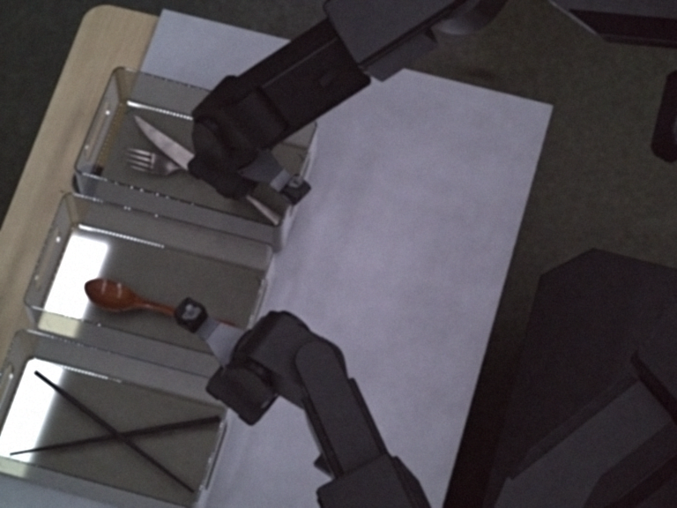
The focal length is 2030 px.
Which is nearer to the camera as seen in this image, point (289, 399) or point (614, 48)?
point (289, 399)

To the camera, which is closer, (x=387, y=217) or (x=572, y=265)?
(x=387, y=217)

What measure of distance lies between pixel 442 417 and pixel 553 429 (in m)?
0.438

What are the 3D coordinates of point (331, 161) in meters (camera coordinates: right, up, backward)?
(-0.009, 0.112, -2.475)

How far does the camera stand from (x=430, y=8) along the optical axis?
6.923ft

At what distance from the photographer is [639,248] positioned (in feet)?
10.272

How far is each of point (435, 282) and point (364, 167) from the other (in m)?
0.175

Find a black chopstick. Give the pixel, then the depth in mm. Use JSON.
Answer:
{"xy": [159, 429], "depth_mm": 2308}

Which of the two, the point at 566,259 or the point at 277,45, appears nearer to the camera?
the point at 277,45

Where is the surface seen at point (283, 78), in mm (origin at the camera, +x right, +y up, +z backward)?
(-59, 187, -2178)

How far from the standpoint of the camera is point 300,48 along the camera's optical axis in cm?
218.0

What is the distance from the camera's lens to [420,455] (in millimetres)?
2311

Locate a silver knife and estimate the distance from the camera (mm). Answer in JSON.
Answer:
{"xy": [179, 156], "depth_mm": 2452}

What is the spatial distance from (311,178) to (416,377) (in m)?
0.287

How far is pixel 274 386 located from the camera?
203.4cm

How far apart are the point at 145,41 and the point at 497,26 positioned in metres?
0.891

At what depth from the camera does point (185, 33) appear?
255.2cm

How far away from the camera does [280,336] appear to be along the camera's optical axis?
2.016 m

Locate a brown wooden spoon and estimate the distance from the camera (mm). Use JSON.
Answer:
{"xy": [101, 287], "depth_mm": 2384}

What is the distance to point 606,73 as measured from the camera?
10.704 ft
